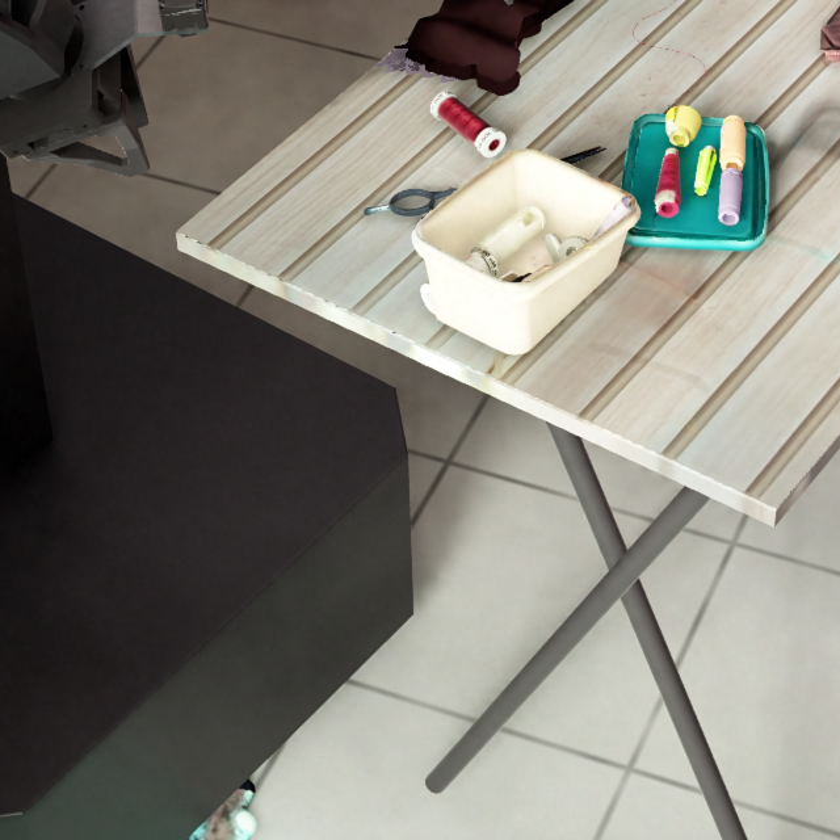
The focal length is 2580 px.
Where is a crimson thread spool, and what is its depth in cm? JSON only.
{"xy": [671, 168], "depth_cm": 168.1}
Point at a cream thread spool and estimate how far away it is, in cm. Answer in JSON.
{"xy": [524, 226], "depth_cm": 164.6}
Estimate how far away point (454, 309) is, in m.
1.588
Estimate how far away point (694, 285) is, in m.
1.634
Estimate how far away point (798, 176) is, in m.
1.714
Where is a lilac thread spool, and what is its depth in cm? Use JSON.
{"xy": [730, 217], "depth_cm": 166.2}
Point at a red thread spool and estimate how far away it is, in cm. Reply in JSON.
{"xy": [473, 126], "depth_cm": 172.5}
